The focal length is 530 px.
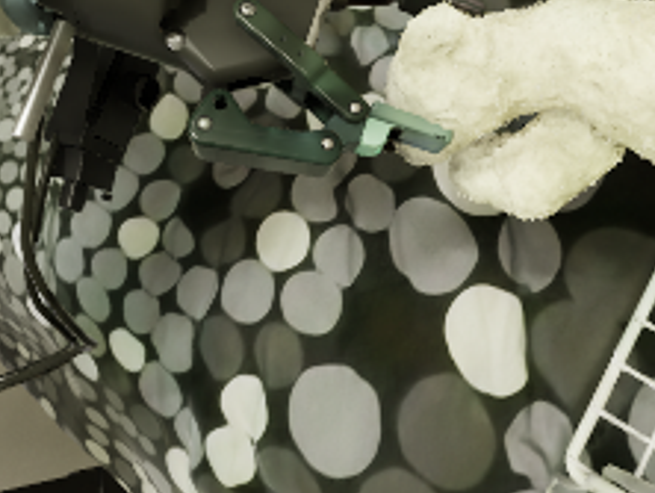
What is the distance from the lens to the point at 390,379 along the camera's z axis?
0.446 m

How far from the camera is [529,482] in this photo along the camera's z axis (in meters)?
0.419

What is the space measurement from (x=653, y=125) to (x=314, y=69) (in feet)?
0.423

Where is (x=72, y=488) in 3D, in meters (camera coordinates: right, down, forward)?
(-0.326, 0.308, 0.771)

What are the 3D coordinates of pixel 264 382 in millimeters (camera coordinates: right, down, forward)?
(-50, 111, 474)

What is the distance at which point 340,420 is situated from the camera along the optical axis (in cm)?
45.4

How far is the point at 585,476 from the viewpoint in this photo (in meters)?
0.268

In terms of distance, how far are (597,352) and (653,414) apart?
0.181ft

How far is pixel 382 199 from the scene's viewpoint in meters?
0.483

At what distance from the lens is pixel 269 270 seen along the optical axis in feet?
1.597

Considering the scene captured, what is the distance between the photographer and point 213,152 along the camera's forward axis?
0.688 feet

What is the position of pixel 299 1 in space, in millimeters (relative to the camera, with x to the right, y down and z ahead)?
(-11, -104, 214)

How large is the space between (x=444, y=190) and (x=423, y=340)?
0.435ft

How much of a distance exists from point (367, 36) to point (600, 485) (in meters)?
0.460

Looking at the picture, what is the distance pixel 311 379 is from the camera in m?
0.461

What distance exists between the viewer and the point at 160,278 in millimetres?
518

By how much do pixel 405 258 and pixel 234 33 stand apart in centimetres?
29.5
